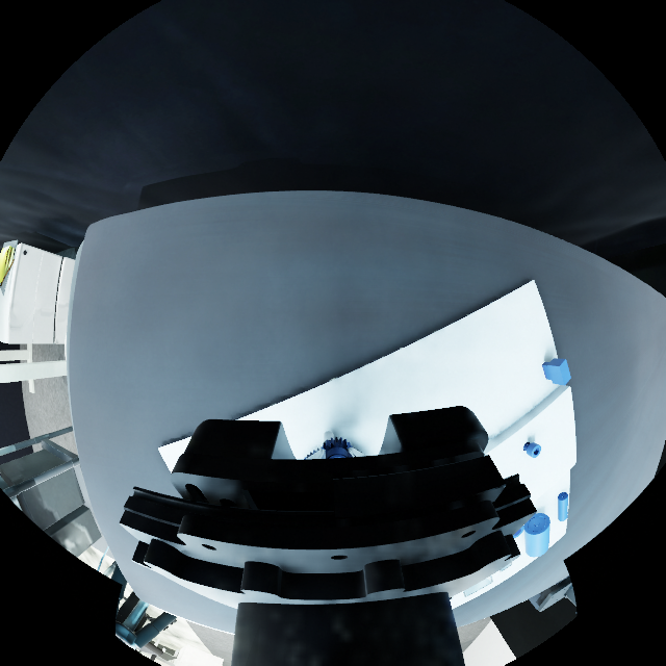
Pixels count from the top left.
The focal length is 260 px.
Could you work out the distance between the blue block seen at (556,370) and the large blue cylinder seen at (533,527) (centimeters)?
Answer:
18.6 centimeters
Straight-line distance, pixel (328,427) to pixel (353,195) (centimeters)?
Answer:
18.8 centimeters
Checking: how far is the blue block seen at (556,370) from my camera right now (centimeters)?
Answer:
16.7 centimeters
